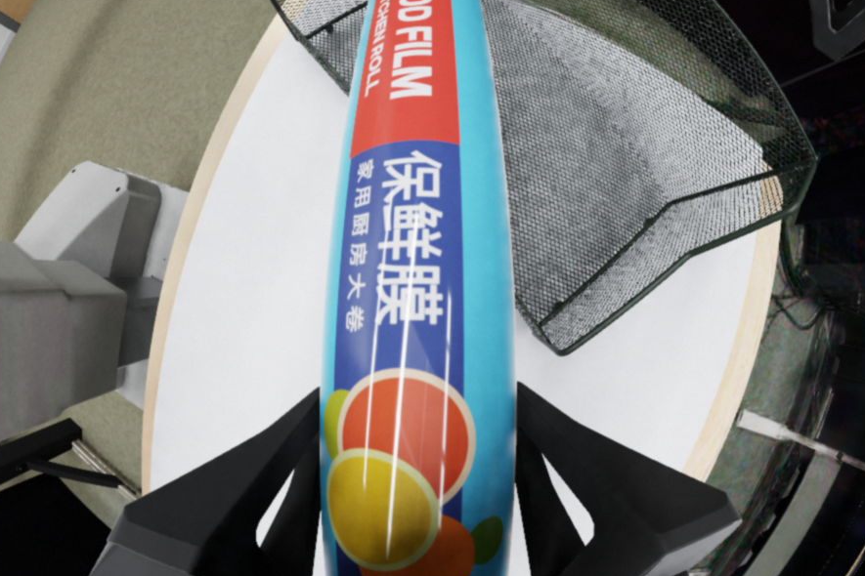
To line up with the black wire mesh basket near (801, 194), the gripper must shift right.
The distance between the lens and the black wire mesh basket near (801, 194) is 9.9 cm.
